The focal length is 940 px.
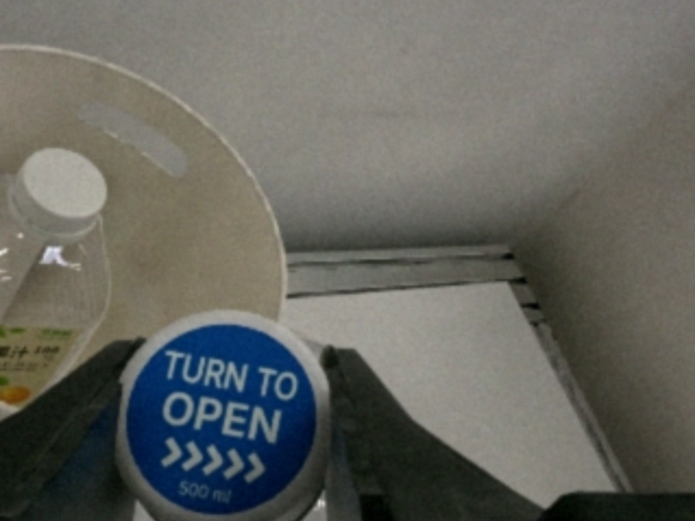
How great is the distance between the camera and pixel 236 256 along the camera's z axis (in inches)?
18.45

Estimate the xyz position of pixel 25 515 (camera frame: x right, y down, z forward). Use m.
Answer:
(-0.028, 0.022, 0.081)

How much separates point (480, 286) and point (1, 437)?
2.713 feet

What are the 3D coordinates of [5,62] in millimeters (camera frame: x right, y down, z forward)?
(-157, -91, 424)

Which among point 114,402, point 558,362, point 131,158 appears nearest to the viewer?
point 114,402

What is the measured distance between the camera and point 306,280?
811 millimetres

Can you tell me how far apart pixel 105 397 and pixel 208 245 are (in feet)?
1.219

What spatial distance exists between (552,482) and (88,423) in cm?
75.6

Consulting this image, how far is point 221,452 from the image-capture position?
12.0cm

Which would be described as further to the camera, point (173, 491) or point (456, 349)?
point (456, 349)

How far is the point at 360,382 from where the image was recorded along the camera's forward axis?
126 millimetres

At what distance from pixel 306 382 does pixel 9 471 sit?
0.145ft

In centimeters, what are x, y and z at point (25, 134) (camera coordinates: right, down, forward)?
(-16.3, -6.4, 46.9)

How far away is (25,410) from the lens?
107 millimetres

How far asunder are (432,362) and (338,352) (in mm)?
681

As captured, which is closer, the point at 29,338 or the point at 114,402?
the point at 114,402

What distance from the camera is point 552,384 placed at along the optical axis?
88.5cm

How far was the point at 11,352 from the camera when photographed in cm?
44.8

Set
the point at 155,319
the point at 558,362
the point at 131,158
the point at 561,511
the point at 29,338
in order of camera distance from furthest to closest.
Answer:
the point at 558,362
the point at 155,319
the point at 131,158
the point at 29,338
the point at 561,511

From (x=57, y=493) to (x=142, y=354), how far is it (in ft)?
0.111

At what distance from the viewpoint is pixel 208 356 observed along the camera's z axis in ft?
0.409

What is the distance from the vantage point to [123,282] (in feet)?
1.757

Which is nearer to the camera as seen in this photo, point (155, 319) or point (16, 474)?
point (16, 474)
